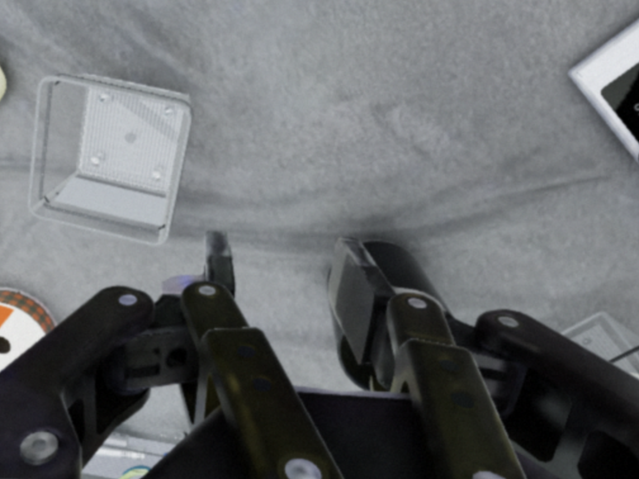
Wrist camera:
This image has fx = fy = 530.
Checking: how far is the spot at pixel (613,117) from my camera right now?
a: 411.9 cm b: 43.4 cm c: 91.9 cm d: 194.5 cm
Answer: b
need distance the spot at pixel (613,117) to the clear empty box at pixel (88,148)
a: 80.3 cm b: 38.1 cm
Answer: b
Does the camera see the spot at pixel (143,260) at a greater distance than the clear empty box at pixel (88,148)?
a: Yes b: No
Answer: a
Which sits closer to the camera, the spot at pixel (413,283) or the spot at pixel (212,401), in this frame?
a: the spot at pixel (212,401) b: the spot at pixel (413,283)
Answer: a
